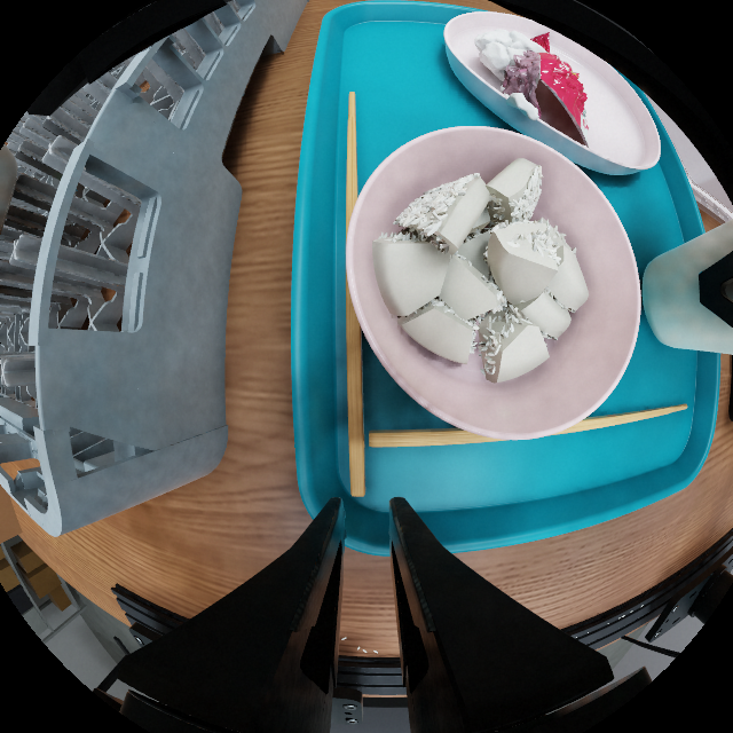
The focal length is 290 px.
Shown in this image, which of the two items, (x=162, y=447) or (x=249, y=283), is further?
(x=249, y=283)

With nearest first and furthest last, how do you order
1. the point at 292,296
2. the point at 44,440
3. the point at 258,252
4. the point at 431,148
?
the point at 44,440 < the point at 431,148 < the point at 292,296 < the point at 258,252

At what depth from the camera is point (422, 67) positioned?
0.412 ft

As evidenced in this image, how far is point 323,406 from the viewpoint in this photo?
130 millimetres

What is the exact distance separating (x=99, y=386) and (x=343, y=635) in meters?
0.216

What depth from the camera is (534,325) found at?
105mm

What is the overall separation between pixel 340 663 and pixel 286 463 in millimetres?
177

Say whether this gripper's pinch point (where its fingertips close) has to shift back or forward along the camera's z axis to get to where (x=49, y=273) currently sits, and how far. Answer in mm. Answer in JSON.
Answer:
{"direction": "back", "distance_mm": 46}

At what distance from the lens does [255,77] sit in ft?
0.444

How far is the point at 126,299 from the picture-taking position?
0.087 meters

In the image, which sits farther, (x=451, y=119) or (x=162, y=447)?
(x=451, y=119)

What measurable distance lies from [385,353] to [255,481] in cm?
11.1

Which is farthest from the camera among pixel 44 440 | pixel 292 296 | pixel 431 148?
pixel 292 296

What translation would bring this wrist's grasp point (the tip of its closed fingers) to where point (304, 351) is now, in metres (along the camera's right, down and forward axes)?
(-0.026, -0.055, 0.028)

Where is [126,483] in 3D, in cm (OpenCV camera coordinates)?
(-8.8, 4.3, 7.6)

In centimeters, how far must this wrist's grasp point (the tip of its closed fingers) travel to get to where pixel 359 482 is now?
4.1

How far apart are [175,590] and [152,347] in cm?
21.7

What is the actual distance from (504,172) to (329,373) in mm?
114

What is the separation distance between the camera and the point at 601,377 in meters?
0.088

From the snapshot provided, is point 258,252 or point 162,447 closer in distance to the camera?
point 162,447

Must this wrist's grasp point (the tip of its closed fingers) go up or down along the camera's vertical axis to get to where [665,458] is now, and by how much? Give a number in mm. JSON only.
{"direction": "down", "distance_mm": 19}

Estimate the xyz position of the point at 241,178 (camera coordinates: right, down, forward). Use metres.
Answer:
(-0.075, -0.113, 0.139)

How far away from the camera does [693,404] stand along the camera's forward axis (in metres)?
0.123

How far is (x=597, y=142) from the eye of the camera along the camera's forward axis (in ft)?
0.385

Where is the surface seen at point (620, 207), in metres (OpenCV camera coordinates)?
(0.169, -0.106, 0.123)

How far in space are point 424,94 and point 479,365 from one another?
17.4cm

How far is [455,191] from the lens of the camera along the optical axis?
0.270 ft
